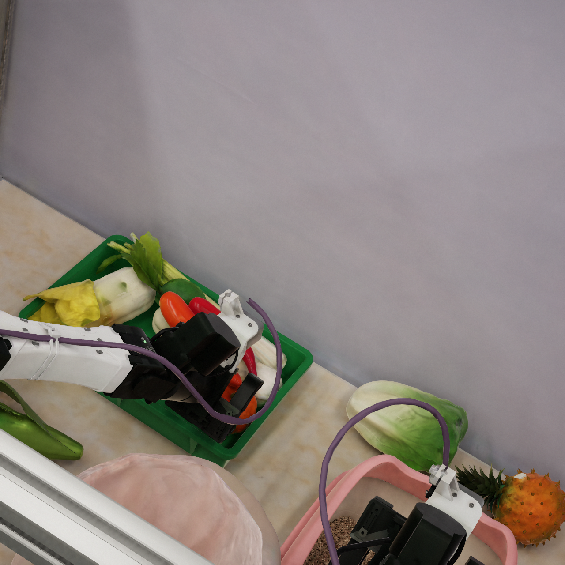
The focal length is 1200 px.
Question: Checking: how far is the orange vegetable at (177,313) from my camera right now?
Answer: 1.74 m, roughly.

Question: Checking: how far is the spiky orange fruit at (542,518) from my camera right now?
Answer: 1.67 m, roughly.

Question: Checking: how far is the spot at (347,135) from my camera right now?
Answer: 1.65 m, roughly.

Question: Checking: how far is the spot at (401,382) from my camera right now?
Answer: 1.86 m, roughly.

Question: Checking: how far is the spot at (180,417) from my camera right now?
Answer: 1.73 m, roughly.

